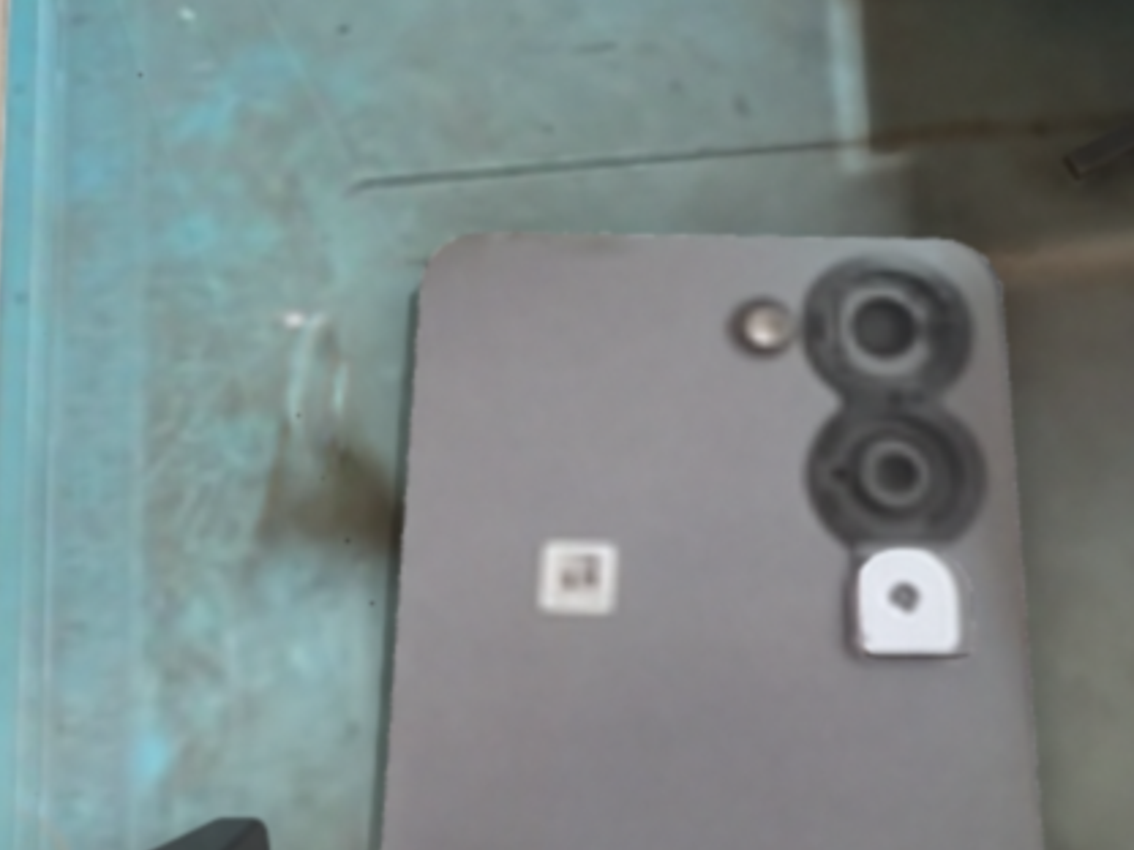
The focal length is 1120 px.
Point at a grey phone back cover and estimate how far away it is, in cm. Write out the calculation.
Pixel: (644, 568)
Edge pixels: (387, 783), (1038, 783)
Span in the image = 1038 - 387 = 651 px
True span ≈ 7.2 cm
Depth = focal length × true span / span in the image = 1120 × 7.2 / 651 = 12.4 cm
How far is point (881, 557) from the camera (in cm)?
13.0
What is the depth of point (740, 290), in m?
0.14
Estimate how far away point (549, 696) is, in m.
0.13
